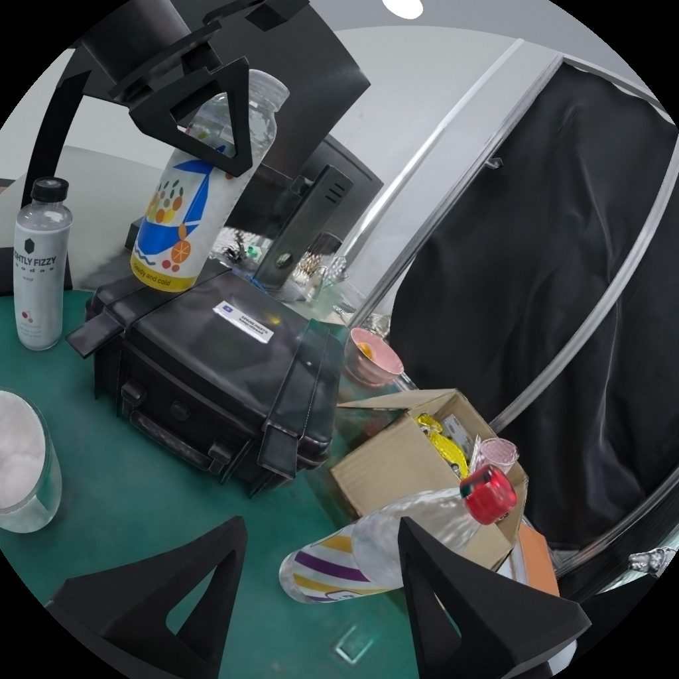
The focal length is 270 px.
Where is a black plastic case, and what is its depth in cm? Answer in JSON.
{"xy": [221, 339], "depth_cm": 23.9}
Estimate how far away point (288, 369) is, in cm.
26.6
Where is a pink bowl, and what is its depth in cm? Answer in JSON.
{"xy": [367, 374], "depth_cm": 56.1}
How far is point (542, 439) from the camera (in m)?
0.495
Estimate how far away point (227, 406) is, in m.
0.202
